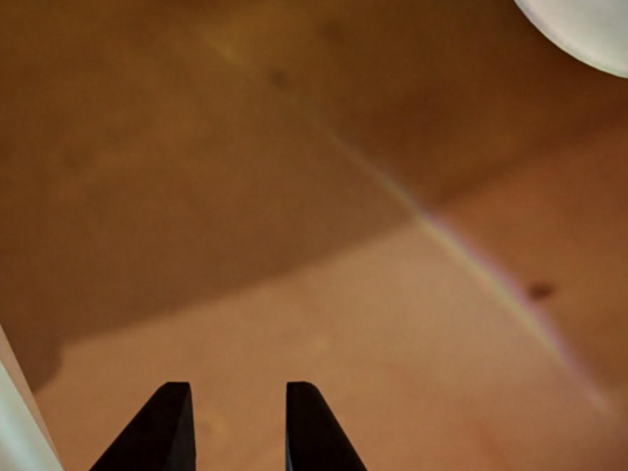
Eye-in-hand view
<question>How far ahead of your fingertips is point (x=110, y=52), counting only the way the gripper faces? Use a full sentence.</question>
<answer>The remaining forward travel before the fingers are even with point (x=110, y=52) is 13.3 cm.</answer>
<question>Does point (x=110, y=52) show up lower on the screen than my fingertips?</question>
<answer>No.</answer>
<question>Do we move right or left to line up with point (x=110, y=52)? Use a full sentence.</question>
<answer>To line up with point (x=110, y=52), the gripper must shift left.</answer>
